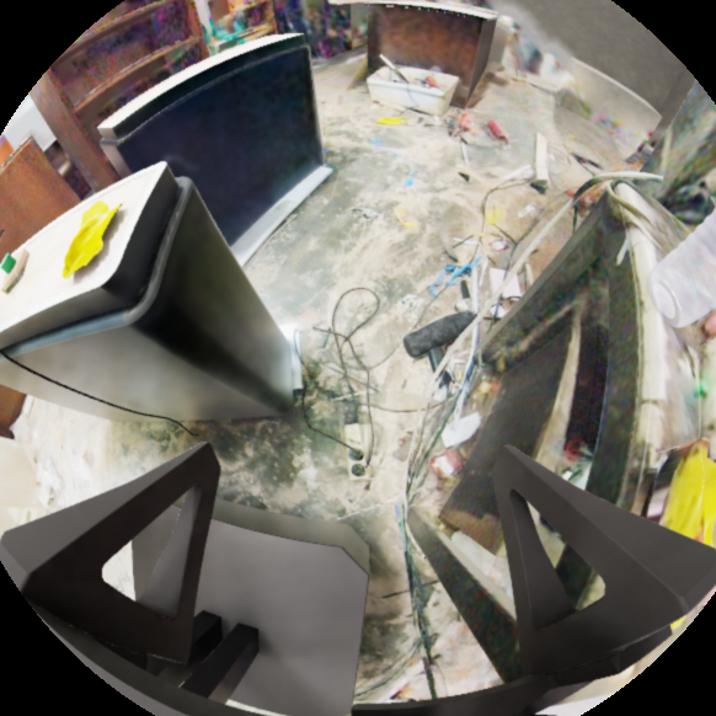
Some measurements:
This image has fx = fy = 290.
est. distance the white scrap near (x=466, y=428) to the hose near (x=461, y=336):
0.36 m
the white rectangular container near (x=432, y=99) depth estimate:
1.22 m
pixel (x=321, y=645) camera depth:
0.42 m
lens-to-empty plastic bottle near (x=674, y=283) distance:
0.12 m
the white scrap near (x=466, y=428) depth (from camera):
0.80 m
the hose near (x=461, y=336) distance from lens:
0.57 m
line length the empty plastic bottle near (x=674, y=283) to the white rectangular container near (x=432, y=99):
1.86 m
